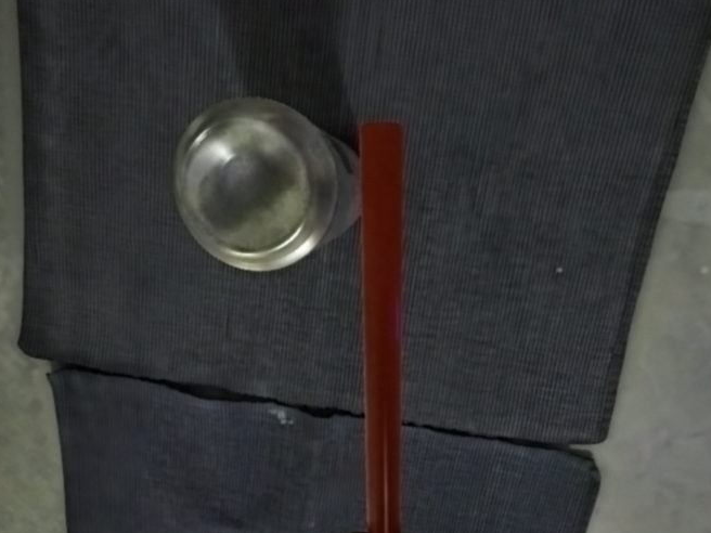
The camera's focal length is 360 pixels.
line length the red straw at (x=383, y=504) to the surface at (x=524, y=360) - 20.7 cm
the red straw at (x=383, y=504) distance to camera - 8.7 cm
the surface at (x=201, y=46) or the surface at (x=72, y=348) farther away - the surface at (x=72, y=348)
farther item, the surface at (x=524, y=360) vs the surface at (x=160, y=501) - the surface at (x=160, y=501)
